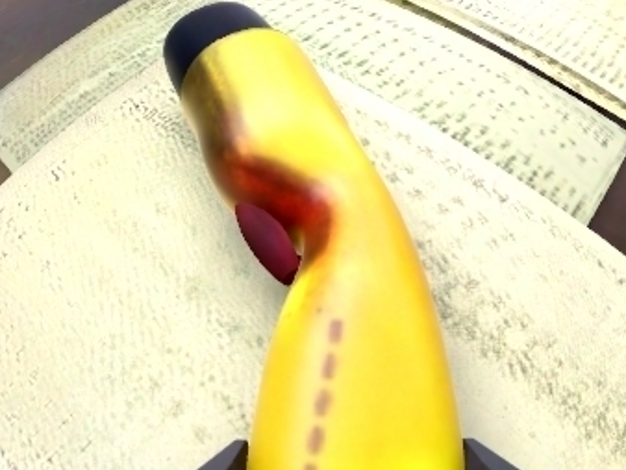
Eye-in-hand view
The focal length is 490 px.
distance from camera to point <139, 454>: 12.5 cm
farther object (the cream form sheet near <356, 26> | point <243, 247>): the cream form sheet near <356, 26>
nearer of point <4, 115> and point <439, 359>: point <439, 359>
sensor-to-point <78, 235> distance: 16.7 cm
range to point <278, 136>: 13.0 cm
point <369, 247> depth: 11.2 cm
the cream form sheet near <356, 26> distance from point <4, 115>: 18.4 cm
